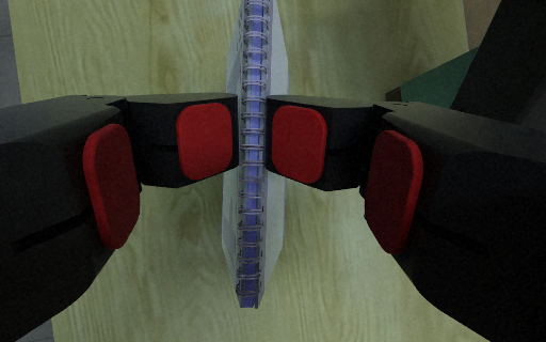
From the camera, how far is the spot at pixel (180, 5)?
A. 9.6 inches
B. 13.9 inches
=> B
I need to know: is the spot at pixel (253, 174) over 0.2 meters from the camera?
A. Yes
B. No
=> B
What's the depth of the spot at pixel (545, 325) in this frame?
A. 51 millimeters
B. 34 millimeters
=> A
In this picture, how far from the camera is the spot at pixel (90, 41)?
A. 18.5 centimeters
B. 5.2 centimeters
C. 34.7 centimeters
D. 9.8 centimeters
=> C
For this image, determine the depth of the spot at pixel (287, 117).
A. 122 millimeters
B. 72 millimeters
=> A
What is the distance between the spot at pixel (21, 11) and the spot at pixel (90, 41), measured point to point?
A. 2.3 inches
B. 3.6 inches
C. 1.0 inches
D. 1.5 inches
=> B
